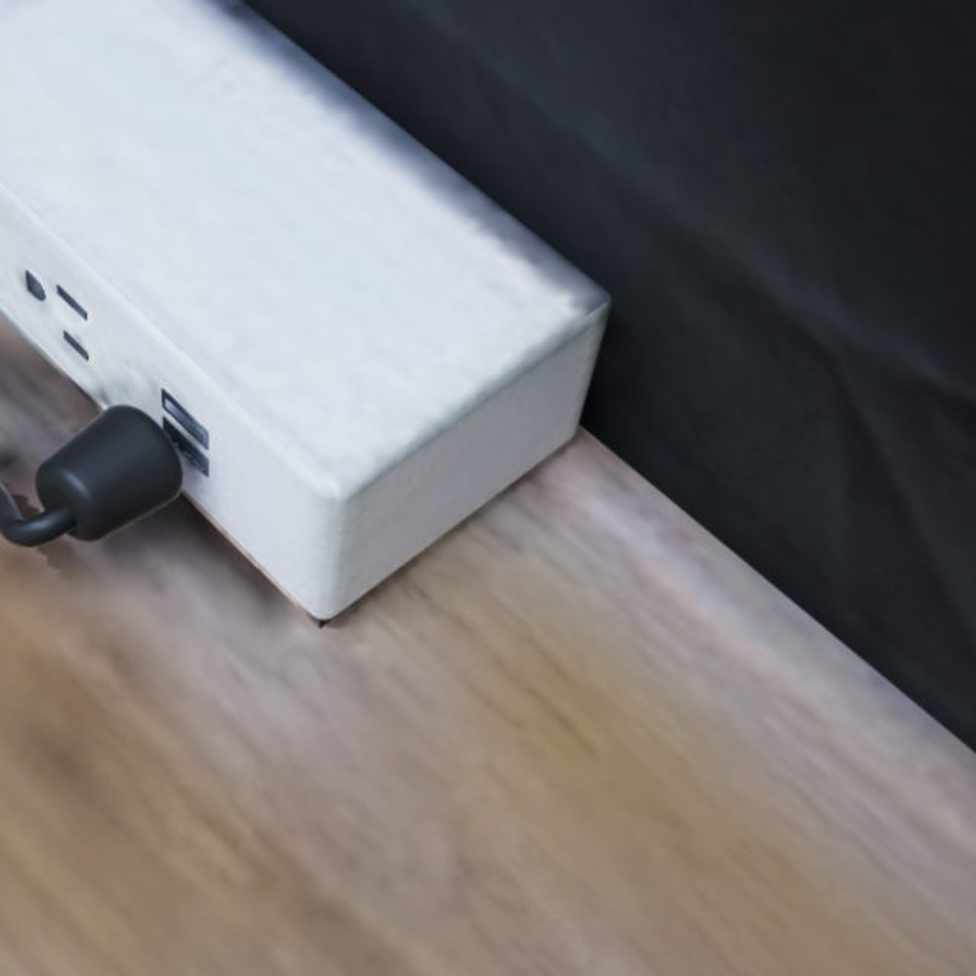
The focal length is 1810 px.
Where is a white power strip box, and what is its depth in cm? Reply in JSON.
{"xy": [159, 156], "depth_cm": 34.6}
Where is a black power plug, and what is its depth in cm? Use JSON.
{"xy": [128, 443], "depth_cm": 32.4}
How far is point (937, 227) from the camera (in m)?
0.254
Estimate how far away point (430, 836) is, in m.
0.320
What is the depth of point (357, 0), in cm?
35.2
